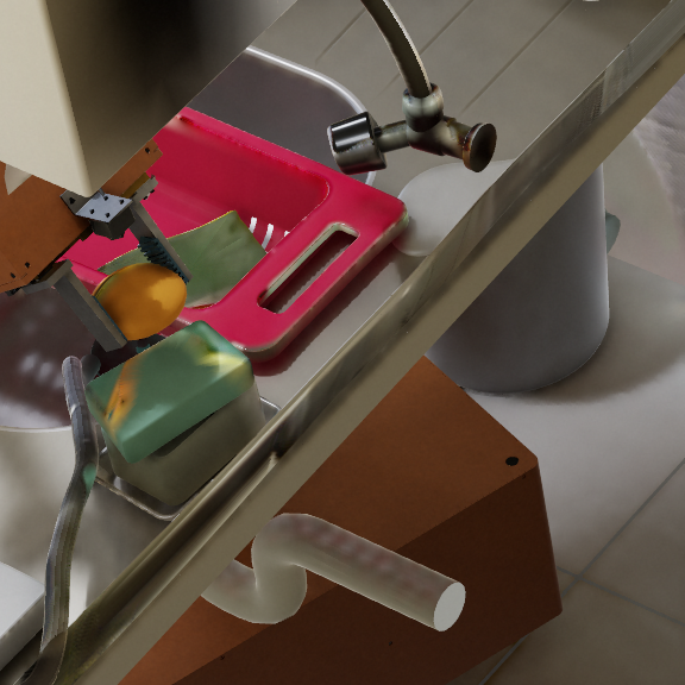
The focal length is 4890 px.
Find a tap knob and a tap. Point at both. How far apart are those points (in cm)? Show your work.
Tap knob: at (358, 161), depth ≈ 369.7 cm
Tap: at (418, 124), depth ≈ 368.6 cm
Offset in the image plane ≈ 5.2 cm
Depth offset = 369.7 - 368.6 = 1.1 cm
Total distance = √(offset in the image plane² + depth offset²) = √(5.2² + 1.1²) = 5.3 cm
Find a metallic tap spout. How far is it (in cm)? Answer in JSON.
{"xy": [404, 44], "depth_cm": 364.6}
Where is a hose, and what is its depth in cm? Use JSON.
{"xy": [76, 497], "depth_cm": 355.4}
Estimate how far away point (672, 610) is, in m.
4.764
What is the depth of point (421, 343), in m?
3.705
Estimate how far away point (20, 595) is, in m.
3.532
